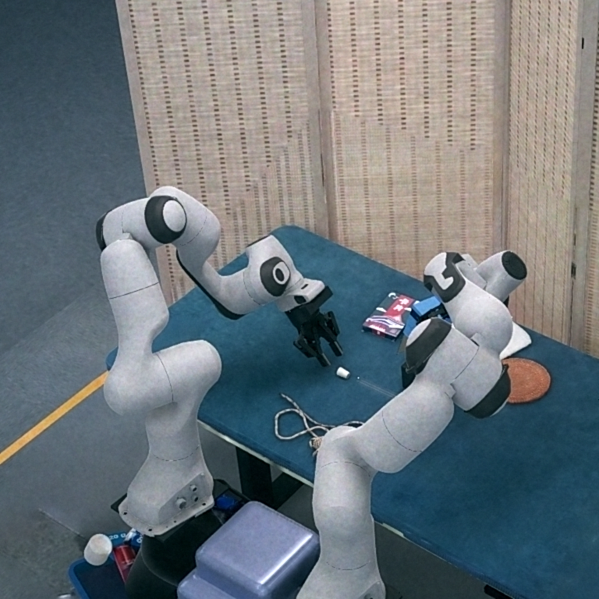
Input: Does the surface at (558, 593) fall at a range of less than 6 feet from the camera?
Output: no
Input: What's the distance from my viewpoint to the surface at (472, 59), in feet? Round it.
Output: 13 feet
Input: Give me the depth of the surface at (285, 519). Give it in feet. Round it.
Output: 11 feet
